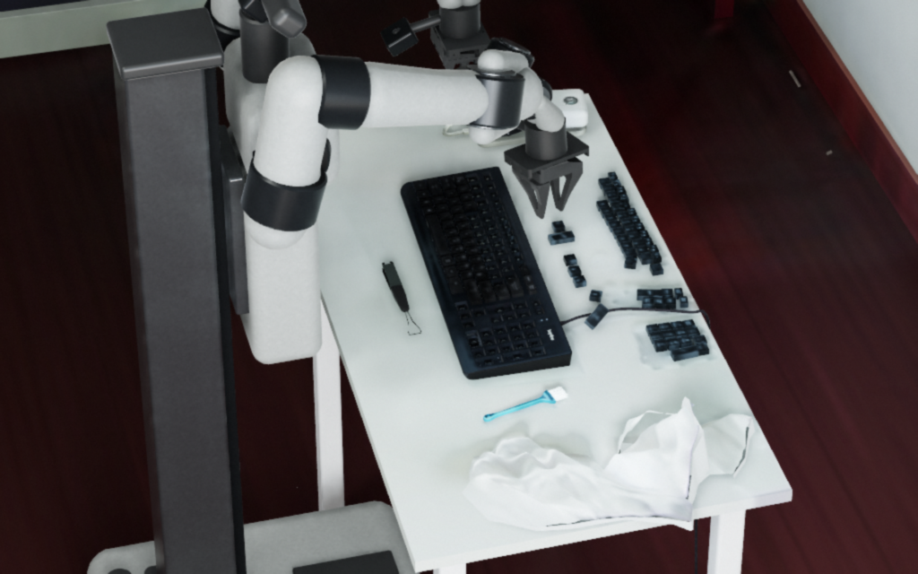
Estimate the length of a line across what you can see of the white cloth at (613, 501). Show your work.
Real size ≈ 29.3 cm
Endpoints: (469, 470), (693, 519)
Size in the image = √((693 − 469)² + (519 − 470)²) = 229 px
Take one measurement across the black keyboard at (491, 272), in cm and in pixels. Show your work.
Real size ≈ 14.9 cm
Endpoints: (434, 292), (535, 257)
Size in the image = √((535 − 434)² + (292 − 257)²) = 107 px
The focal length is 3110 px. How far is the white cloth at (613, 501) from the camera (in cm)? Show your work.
Depth = focal length × real size ÷ size in the image = 3110 × 29.3 ÷ 229 = 397.9 cm
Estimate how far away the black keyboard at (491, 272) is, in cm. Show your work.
Depth = focal length × real size ÷ size in the image = 3110 × 14.9 ÷ 107 = 433.1 cm
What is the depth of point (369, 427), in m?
4.01
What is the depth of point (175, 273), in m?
3.96
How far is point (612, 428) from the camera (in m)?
4.00
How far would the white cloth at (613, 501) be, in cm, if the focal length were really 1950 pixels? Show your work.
Depth = focal length × real size ÷ size in the image = 1950 × 29.3 ÷ 229 = 249.5 cm
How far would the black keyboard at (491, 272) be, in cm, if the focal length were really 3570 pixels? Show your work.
Depth = focal length × real size ÷ size in the image = 3570 × 14.9 ÷ 107 = 497.1 cm
